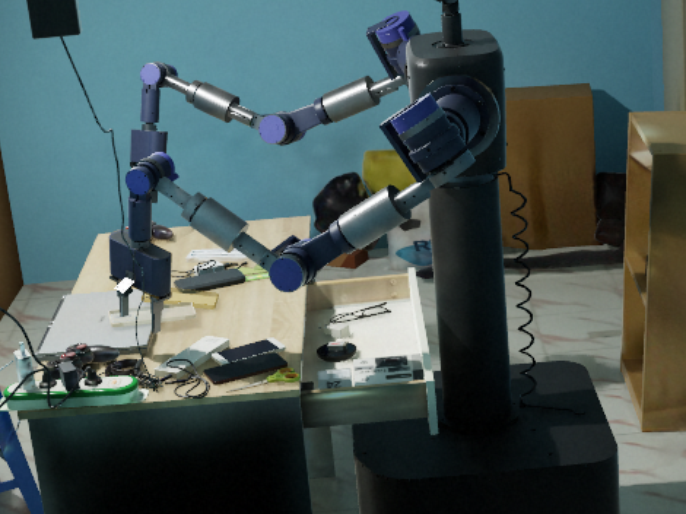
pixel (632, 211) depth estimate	470 centimeters
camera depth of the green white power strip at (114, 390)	312 centimeters
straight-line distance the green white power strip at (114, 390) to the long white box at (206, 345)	29 centimeters
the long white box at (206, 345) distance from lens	335 centimeters
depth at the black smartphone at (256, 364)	324 centimeters
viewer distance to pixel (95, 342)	341 centimeters
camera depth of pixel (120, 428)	316 centimeters
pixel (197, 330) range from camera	347 centimeters
